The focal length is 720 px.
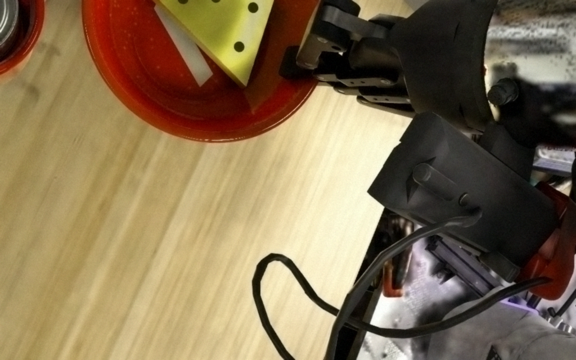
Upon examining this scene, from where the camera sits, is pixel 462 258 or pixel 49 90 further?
pixel 462 258

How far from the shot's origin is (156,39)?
495 mm

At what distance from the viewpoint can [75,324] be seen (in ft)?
1.772

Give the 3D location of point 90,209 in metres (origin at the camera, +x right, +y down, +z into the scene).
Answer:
(-0.149, 0.022, 0.547)

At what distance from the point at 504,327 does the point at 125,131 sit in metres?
0.478

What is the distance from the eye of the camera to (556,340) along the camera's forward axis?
28.35 inches

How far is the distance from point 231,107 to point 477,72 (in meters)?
0.202

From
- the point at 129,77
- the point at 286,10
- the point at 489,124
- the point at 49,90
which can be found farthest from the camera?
the point at 49,90

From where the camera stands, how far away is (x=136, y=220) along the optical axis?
558 mm

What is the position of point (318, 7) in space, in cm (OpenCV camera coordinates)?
(1.7, -9.4, 39.1)

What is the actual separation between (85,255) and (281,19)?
22.8 centimetres

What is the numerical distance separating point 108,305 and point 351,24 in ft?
0.963

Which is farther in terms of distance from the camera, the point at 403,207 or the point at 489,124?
the point at 489,124

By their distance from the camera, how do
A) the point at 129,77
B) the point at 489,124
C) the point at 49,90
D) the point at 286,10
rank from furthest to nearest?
the point at 49,90, the point at 286,10, the point at 129,77, the point at 489,124

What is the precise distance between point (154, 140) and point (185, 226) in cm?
7.1

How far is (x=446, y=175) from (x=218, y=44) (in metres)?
0.222

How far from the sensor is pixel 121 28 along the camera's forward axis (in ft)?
1.574

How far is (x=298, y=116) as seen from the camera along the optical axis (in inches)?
23.77

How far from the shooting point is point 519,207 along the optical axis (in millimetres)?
353

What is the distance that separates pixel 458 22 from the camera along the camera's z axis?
35.5 cm

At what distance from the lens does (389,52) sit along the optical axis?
0.385 meters

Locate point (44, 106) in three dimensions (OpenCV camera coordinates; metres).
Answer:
(-0.182, -0.055, 0.539)

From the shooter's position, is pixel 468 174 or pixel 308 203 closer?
pixel 468 174
